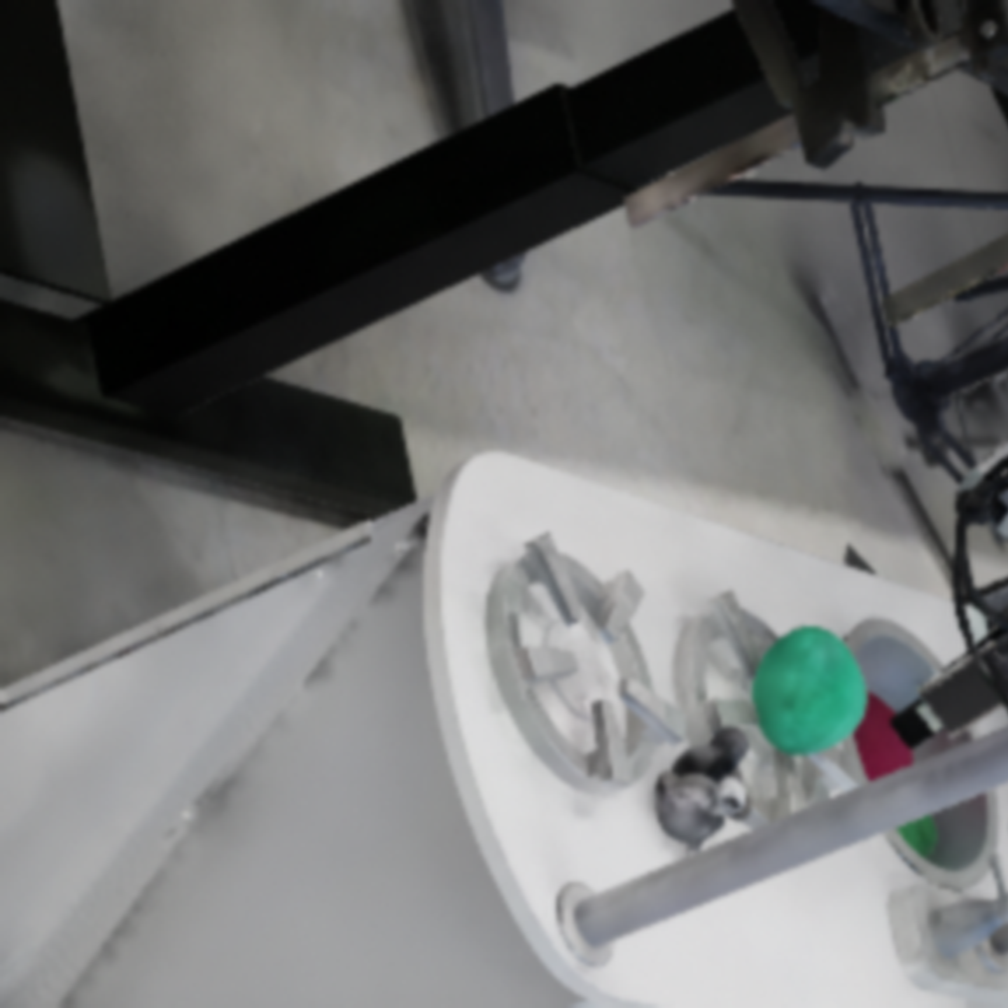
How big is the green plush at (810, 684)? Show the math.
Physical span ≈ 6.9 cm
Edge pixels: (810, 627), (810, 755)
Apparent span = 755 − 627 = 128 px
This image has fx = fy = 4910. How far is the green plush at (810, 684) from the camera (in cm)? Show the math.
Distance = focal length × physical span ÷ apparent span = 4910 × 6.9 ÷ 128 = 264.7 cm
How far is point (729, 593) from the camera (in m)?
2.654
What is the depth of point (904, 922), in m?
2.722
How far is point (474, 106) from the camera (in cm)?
352.5
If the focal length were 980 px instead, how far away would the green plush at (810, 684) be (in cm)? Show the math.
Distance = focal length × physical span ÷ apparent span = 980 × 6.9 ÷ 128 = 52.8 cm
